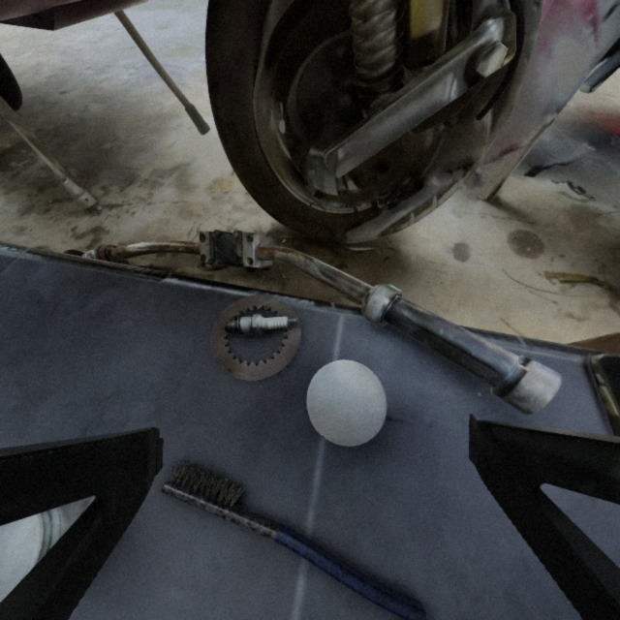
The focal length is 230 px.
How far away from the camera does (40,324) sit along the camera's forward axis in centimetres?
25.6

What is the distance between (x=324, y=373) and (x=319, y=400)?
0.019m

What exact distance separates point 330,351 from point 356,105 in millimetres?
285

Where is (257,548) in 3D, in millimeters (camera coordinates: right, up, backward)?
(-40, -183, -175)

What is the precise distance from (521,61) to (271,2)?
0.276 m

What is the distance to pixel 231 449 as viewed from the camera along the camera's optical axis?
0.667 feet

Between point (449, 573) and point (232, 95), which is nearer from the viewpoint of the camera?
point (449, 573)

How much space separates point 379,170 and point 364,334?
0.273 meters

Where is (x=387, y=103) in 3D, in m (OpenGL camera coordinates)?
(0.082, 0.218, -0.241)

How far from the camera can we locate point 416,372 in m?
0.230

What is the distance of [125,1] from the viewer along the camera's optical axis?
386mm

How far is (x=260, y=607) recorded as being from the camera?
162 millimetres

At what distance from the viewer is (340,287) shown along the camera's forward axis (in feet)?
0.827

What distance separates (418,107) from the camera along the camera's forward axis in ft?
0.764

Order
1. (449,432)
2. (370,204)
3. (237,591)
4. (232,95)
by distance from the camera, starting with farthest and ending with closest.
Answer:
(370,204) → (232,95) → (449,432) → (237,591)

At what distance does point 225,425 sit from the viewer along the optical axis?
211 mm
